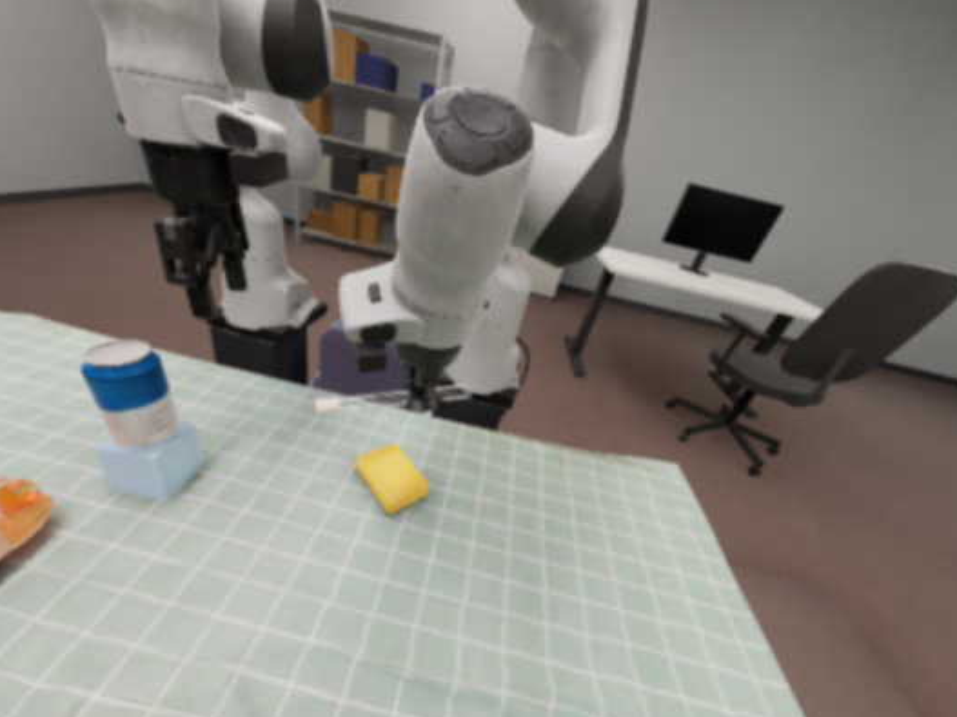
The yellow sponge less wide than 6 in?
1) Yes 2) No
1
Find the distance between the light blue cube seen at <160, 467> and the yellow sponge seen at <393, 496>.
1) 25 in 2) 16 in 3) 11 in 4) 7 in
3
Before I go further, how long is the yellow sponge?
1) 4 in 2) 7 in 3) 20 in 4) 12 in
1
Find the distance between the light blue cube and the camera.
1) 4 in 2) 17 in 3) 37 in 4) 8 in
2
